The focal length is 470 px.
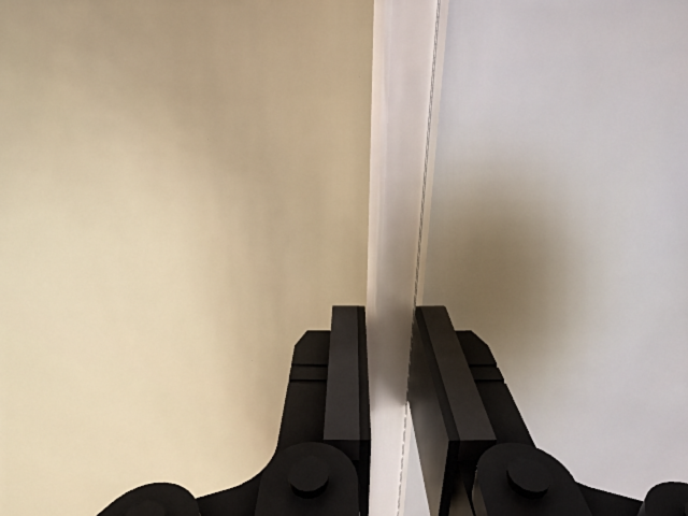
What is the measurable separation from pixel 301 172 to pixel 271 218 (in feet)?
0.06

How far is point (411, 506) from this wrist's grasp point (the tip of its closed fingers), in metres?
0.09

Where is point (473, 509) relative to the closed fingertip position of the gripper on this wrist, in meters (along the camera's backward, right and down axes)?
(0.036, 0.007, 0.011)

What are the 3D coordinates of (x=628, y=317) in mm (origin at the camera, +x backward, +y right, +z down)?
(-145, 88, 18)

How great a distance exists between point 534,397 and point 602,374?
0.03 metres

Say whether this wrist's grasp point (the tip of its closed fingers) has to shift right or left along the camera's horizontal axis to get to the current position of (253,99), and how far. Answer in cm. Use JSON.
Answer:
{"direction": "left", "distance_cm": 3.4}

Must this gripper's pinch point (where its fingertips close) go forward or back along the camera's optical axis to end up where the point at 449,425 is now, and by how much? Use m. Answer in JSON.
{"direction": "back", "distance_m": 0.029}

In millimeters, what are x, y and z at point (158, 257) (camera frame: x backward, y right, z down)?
(-140, -55, 0)

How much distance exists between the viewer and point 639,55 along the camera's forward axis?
0.345 ft

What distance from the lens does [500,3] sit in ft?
0.30

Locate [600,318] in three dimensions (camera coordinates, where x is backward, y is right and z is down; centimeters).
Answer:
(-14.2, 7.7, 1.8)

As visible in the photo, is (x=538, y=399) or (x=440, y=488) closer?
(x=440, y=488)

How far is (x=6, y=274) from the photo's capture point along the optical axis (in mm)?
130

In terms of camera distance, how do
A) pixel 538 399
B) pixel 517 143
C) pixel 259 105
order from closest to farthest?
pixel 517 143
pixel 259 105
pixel 538 399

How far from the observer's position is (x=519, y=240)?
4.69 inches

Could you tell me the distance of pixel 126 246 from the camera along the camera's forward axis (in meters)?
0.14

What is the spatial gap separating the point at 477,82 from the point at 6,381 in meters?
0.16

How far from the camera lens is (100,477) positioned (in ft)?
0.56

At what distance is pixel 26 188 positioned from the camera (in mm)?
122

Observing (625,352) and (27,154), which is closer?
(27,154)

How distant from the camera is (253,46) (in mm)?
122

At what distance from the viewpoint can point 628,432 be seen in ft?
0.57

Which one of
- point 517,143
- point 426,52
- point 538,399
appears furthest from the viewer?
point 538,399

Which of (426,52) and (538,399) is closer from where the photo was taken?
(426,52)

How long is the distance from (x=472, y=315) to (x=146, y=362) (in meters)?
0.10

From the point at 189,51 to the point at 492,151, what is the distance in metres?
0.08

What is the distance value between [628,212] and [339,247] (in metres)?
0.08
